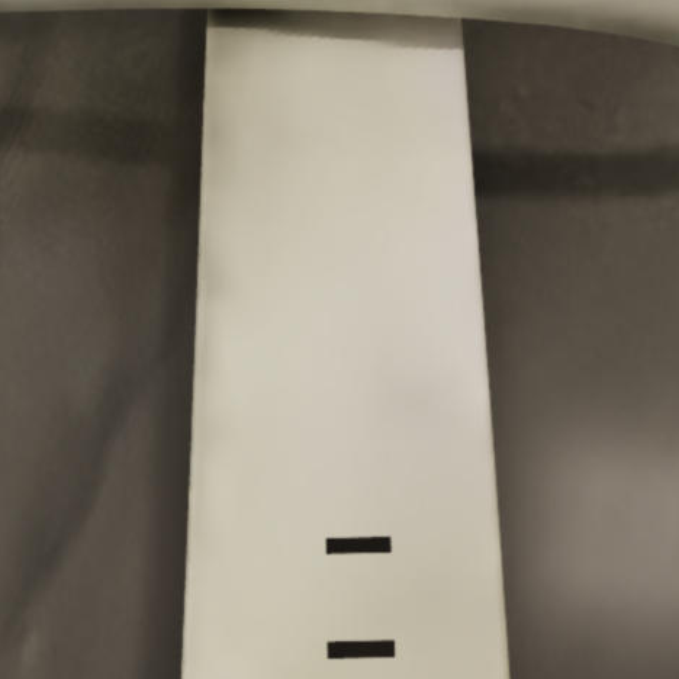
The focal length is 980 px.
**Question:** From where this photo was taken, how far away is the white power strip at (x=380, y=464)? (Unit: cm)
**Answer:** roughly 12.2 centimetres

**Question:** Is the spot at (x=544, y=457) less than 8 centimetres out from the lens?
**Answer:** nope

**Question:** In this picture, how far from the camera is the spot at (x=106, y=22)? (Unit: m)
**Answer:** roughly 0.195 metres

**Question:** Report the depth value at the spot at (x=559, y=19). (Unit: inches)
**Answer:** roughly 5.7 inches

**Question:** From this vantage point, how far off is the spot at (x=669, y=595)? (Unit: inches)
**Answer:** roughly 6.1 inches

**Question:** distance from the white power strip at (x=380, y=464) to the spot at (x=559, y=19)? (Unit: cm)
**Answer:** roughly 7.0 centimetres

